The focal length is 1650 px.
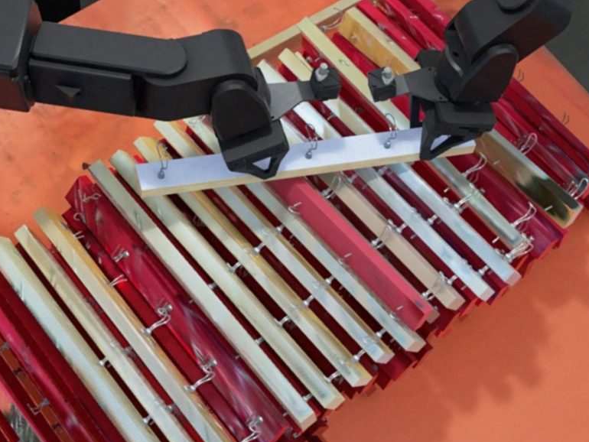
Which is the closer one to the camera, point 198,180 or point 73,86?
point 73,86

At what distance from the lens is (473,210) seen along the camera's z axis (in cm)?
186.6

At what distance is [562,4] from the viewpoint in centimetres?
166.7

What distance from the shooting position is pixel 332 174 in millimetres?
1843

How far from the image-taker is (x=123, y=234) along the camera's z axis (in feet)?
6.05

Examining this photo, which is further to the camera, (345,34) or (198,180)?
(345,34)

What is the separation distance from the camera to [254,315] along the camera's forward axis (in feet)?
5.81

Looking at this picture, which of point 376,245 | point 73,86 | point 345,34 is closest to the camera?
point 73,86

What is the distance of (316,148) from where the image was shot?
69.54 inches

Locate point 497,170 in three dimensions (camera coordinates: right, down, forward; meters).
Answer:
(0.240, -0.059, 1.955)

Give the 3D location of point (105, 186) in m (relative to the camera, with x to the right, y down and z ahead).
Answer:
(-0.210, -0.038, 1.830)

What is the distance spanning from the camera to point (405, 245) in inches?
71.05

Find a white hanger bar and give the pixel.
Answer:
(174, 170)

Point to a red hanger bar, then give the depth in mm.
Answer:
(116, 242), 1851 mm

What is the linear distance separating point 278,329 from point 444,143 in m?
0.27

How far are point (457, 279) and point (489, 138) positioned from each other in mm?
174

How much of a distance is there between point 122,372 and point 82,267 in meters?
0.13

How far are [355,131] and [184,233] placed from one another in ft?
0.76

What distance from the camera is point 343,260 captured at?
178.8 cm
